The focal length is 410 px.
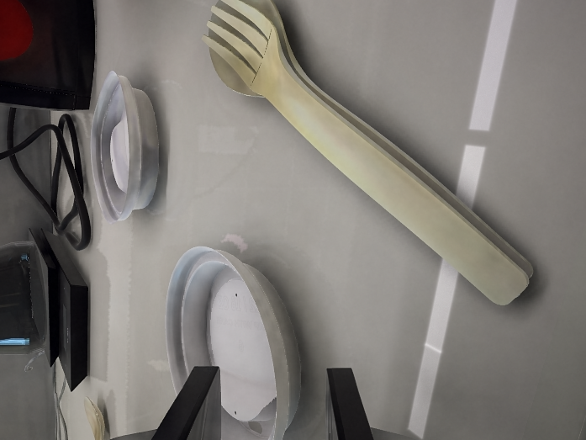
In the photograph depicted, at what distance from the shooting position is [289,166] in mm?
152

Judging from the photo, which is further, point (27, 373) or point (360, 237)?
point (27, 373)

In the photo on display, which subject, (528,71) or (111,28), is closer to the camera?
(528,71)

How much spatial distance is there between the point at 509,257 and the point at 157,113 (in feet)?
0.702

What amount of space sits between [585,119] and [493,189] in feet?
0.071

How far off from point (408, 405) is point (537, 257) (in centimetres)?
5.6

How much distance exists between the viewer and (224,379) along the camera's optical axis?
18.9cm

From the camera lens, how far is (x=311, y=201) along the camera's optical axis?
0.143m

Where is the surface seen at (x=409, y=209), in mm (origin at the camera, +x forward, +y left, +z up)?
(103, -29, 3)

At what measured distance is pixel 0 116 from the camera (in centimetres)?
47.9

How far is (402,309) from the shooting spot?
116 mm

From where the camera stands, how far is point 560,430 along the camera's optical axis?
8.6 cm

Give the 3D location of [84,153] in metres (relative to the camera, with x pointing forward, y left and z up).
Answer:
(0.389, 0.197, 0.063)

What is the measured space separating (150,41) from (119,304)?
19.9 cm

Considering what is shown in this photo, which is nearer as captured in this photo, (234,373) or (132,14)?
(234,373)

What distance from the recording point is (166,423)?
8.1 centimetres

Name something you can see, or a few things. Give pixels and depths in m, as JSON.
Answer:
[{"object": "black coffee grinder", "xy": [87, 60], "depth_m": 0.338}, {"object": "white cup lid", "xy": [115, 156], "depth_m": 0.285}, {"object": "cream fork", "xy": [435, 220], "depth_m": 0.098}, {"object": "black power cord", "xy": [76, 172], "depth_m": 0.389}, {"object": "black scale", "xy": [63, 303], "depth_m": 0.419}]

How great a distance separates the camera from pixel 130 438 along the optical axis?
0.082m
